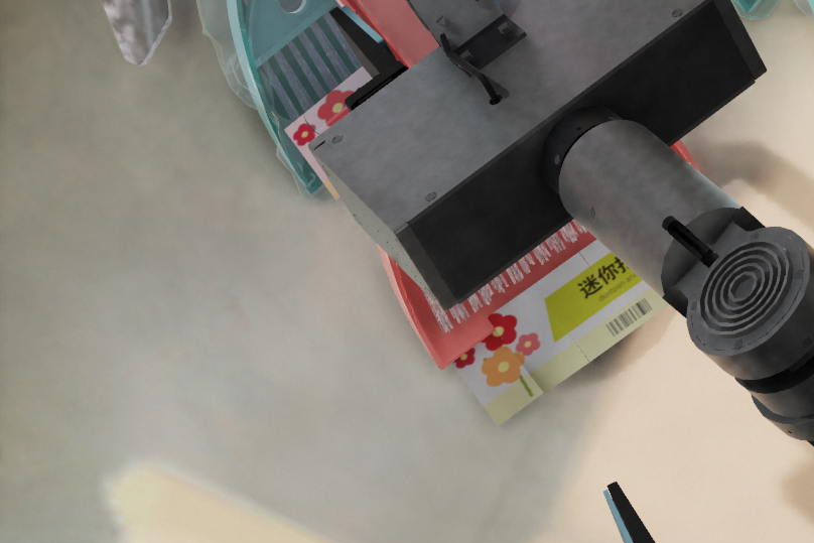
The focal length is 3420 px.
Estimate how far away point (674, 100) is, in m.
1.27
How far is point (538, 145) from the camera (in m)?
1.25
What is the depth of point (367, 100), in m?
1.31
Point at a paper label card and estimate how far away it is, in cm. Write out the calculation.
Position in the image: (614, 311)
Edge pixels: (527, 288), (583, 366)
Size in pixels = √((583 − 527)² + (366 − 288)²) = 96 px
Actual size ≈ 4.0 cm
Depth = focal length × actual size / size in pixels = 3420 × 4.0 / 96 = 142.5 cm
